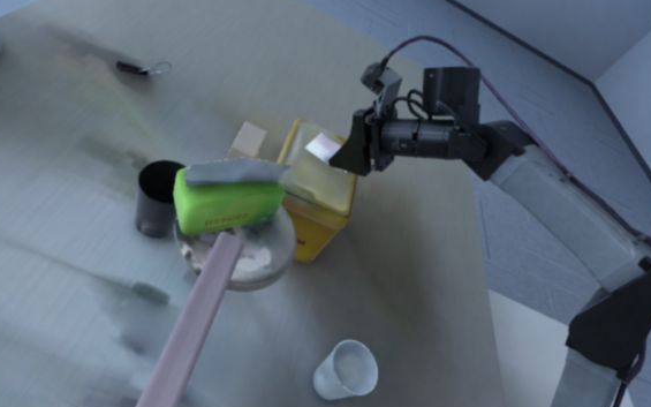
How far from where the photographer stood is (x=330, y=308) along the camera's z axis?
72.2 cm

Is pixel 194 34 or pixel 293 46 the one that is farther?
pixel 293 46

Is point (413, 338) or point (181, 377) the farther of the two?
point (413, 338)

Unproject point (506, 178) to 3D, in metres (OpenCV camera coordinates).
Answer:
(0.221, -0.031, 0.491)

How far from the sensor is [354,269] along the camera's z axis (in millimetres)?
804

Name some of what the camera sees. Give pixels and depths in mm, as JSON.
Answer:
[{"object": "white cup", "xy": [337, 369], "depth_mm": 648}, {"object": "green tissue pack", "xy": [207, 170], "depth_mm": 471}]

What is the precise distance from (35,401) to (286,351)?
0.331 meters

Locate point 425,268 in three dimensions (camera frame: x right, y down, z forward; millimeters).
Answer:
(225, 145, 898)

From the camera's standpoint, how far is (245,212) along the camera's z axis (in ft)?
1.706

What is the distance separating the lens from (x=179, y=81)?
3.034 feet

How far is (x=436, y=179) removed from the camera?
1146 millimetres

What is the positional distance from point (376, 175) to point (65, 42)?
770mm

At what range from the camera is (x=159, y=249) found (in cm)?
64.7

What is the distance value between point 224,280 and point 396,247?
64.2cm

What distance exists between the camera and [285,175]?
25.59 inches

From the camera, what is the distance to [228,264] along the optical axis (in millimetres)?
314

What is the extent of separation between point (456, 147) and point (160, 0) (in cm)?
99.1

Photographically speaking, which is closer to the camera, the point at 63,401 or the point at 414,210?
the point at 63,401
